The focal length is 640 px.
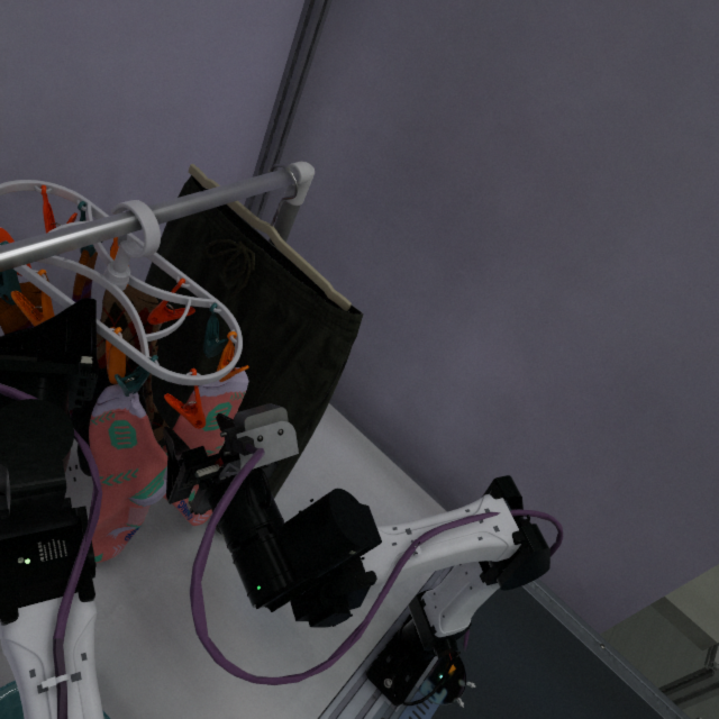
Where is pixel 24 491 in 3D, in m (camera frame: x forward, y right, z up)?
(0.439, -0.231, -0.091)

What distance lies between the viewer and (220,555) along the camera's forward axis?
103.2 cm

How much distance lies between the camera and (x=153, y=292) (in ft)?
2.25

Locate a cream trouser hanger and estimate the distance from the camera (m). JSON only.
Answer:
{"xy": [296, 260], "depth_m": 0.807}

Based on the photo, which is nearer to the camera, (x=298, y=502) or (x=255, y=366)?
(x=255, y=366)

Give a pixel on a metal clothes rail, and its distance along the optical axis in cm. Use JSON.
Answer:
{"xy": [8, 252], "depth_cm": 51.1}

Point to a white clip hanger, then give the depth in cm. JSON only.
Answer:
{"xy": [148, 364], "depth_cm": 62.5}

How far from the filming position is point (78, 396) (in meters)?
0.59

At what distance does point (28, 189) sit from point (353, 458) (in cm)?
77.1

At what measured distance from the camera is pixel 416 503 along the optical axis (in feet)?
4.09

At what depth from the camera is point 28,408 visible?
46.5cm

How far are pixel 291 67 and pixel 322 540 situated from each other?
0.86 m

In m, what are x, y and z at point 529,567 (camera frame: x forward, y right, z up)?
(0.715, 0.191, -0.234)

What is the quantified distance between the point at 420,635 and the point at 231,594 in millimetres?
297

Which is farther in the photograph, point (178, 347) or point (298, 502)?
point (298, 502)

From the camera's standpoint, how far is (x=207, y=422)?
780 mm

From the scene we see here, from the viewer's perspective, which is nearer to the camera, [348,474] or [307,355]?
[307,355]

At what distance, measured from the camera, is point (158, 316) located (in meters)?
0.74

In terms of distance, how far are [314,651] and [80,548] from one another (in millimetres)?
602

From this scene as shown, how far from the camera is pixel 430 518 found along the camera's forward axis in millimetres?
678
